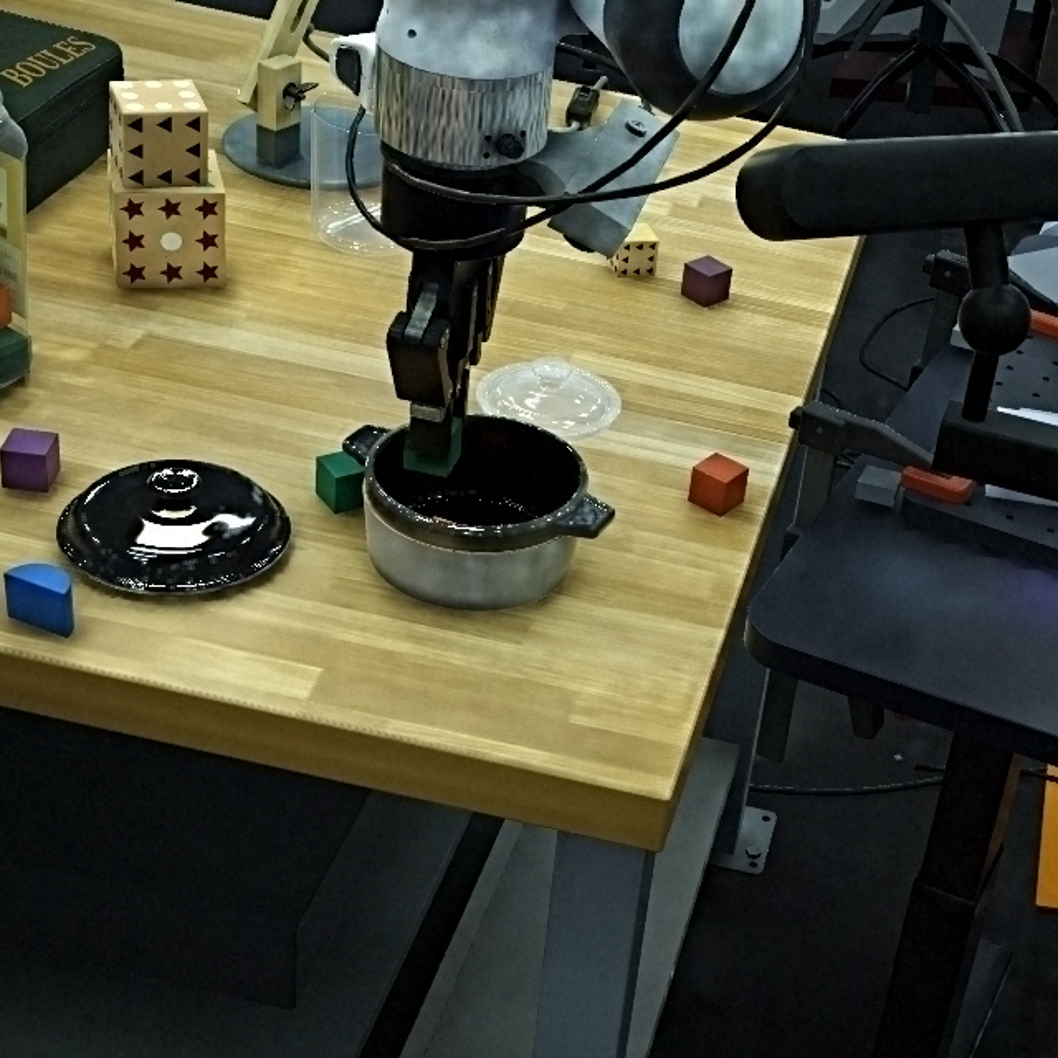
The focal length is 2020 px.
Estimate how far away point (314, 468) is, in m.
1.214
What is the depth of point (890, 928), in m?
2.026
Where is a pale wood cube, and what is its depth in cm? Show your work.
Location: (185, 253)
Edges: (109, 218), (224, 218)
Span in the image = 224 - 109 = 115 px
True span ~ 7.5 cm
Distance = focal length * true span / span in the image = 2020 * 7.5 / 115 = 131.7 cm
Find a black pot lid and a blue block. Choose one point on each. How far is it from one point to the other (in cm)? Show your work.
Black pot lid: pixel (185, 541), depth ~ 109.3 cm
Blue block: pixel (52, 592), depth ~ 103.1 cm
Offset in the image plane ~ 5.5 cm
Depth offset = 109.3 - 103.1 = 6.2 cm
Total distance = sqrt(offset in the image plane**2 + depth offset**2) = sqrt(5.5**2 + 6.2**2) = 8.3 cm
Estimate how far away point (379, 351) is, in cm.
134.3
